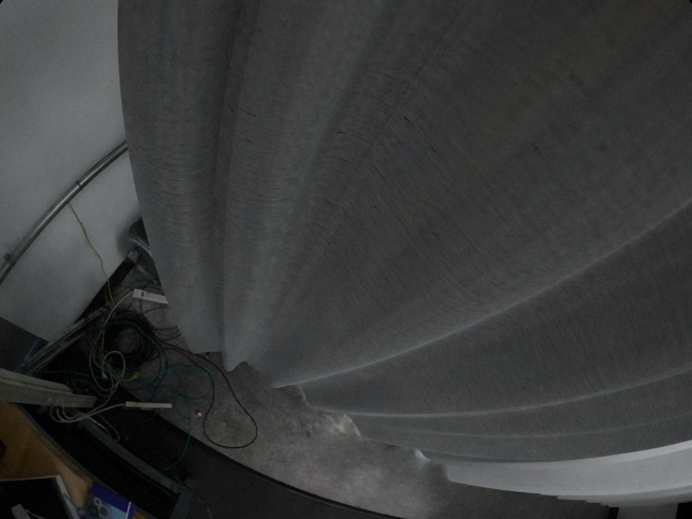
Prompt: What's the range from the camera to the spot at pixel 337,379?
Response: About 1.005 m

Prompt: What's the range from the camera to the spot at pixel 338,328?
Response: About 0.451 m

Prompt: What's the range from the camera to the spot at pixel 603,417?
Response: About 0.377 m

